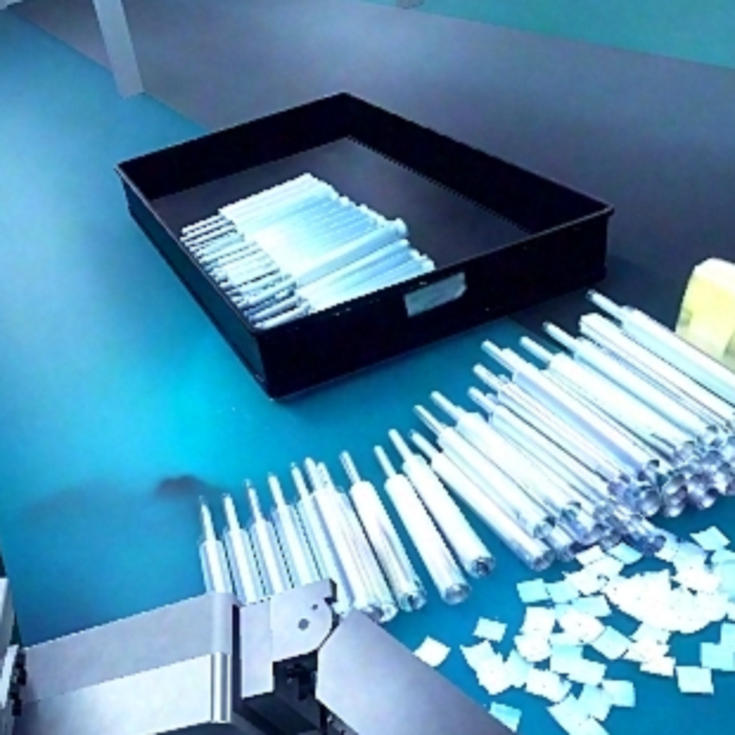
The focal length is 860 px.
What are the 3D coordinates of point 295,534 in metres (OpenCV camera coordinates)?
(-0.048, 0.107, 0.528)

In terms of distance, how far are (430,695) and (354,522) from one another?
1.204 ft

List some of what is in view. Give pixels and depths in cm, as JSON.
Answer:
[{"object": "black tray", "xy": [408, 171], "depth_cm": 104.3}, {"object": "white cylinder", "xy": [622, 411], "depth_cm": 53.5}]

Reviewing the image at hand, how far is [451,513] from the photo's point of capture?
531 mm

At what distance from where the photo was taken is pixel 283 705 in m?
0.189

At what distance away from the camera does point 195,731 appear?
0.179 m

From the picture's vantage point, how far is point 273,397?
686mm

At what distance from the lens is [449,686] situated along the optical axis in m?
0.169

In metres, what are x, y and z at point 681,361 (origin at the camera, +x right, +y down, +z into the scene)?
(0.182, 0.002, 0.565)

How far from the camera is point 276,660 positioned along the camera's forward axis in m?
0.189

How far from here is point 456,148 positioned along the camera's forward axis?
947mm

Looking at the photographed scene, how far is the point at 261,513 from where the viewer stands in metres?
0.549

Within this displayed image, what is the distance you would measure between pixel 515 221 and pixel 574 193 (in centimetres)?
9.8

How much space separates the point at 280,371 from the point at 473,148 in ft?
1.192
